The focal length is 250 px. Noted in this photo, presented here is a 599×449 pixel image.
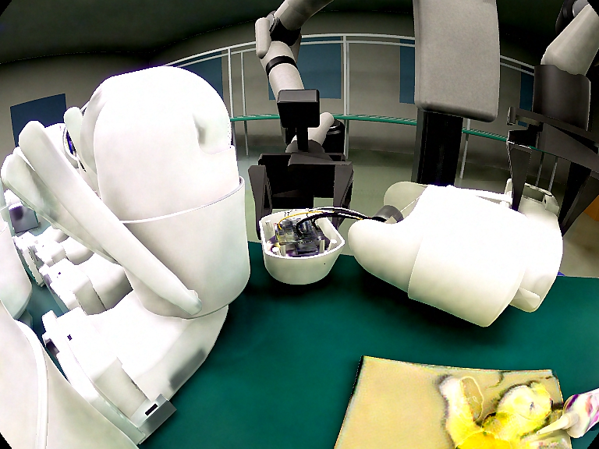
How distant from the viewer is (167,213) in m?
0.110

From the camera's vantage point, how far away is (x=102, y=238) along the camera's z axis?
8.7 centimetres

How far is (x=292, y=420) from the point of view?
0.395 ft

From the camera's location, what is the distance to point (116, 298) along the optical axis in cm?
17.0

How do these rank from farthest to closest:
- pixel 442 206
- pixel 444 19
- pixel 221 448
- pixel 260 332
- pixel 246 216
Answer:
pixel 246 216 > pixel 444 19 > pixel 260 332 > pixel 442 206 > pixel 221 448

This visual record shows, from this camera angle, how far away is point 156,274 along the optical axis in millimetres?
105

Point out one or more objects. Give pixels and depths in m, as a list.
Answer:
- white cap (292, 261): 0.185 m

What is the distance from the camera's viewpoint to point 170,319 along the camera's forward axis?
13.2 centimetres

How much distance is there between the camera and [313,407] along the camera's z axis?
129 mm

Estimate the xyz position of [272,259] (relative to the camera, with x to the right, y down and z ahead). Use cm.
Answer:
(-2.1, 2.7, 19.0)

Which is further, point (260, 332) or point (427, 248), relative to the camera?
point (260, 332)

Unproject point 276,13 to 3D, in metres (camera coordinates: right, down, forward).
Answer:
(-0.049, -0.448, 0.400)

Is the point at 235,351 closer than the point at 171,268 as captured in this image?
No

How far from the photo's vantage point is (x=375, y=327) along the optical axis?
0.611ft

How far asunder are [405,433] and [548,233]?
0.183 meters

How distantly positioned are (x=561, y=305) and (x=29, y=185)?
0.436 meters

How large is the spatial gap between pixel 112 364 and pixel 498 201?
28.2 cm

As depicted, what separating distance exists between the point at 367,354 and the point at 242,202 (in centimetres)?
13.9
